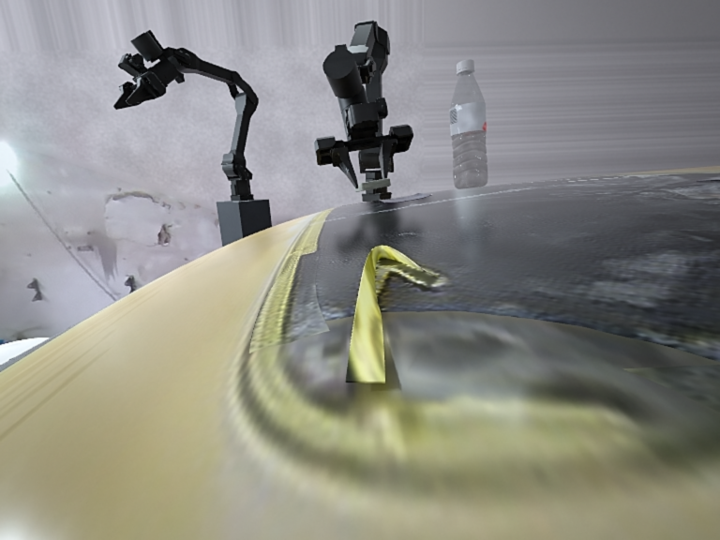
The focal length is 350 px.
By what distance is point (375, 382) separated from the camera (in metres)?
0.10

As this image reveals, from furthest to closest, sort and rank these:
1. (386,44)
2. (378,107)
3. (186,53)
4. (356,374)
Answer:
1. (186,53)
2. (386,44)
3. (378,107)
4. (356,374)

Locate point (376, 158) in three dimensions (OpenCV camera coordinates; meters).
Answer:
(0.043, -0.292, 0.907)

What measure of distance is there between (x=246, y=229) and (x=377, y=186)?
81.3cm

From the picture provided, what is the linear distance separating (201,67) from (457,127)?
0.95m

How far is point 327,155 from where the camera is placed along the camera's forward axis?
66.4 centimetres

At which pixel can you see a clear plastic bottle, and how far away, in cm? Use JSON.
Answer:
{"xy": [465, 119], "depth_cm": 62.6}

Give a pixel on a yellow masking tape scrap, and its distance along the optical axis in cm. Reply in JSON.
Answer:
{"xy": [371, 351], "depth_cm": 12.0}

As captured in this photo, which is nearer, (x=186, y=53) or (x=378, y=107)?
(x=378, y=107)

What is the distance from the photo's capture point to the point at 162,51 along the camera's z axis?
3.378ft

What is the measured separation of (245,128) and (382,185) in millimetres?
907

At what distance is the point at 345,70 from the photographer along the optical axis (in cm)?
58.4

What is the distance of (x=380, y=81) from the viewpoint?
34.68 inches

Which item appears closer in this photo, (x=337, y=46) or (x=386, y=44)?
(x=337, y=46)

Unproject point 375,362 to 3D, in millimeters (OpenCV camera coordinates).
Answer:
(5, 30, 114)

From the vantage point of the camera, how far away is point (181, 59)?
1.06 metres

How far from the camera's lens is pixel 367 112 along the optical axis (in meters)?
0.59

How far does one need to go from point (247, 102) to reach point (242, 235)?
1.597ft

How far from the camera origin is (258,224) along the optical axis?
1324 mm
